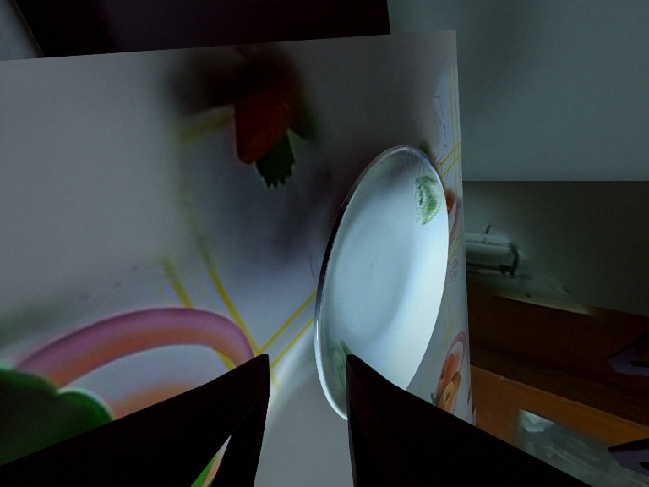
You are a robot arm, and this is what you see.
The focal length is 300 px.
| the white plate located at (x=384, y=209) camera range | 7.8 inches |
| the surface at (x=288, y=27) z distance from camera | 44.3 inches |
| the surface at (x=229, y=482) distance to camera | 2.9 inches |
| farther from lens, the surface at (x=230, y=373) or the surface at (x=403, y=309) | the surface at (x=403, y=309) |
